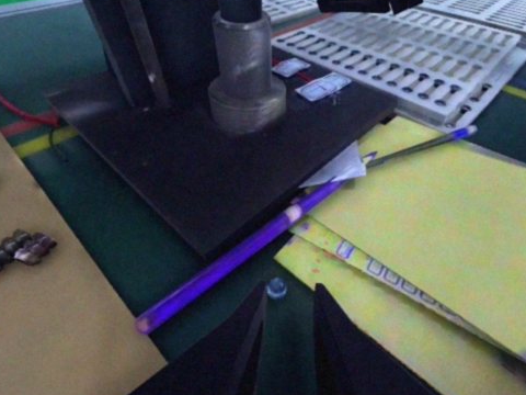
**Question:** how far the yellow sheet seen at (521, 268) from gripper fingers
**Answer:** 123 mm.

**Question:** how far the white tray seen at (454, 47) from gripper fingers
**Answer:** 351 mm.

**Question:** how far the spot at pixel (115, 15) from gripper fingers
**Answer:** 202 mm.

**Question:** how far the black press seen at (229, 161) from gripper fingers
**Answer:** 103 mm.

**Question:** how far the spot at pixel (169, 189) from gripper fingers
**Answer:** 101 mm.

**Question:** how far the spot at pixel (44, 128) from gripper fingers
**Answer:** 247 mm.

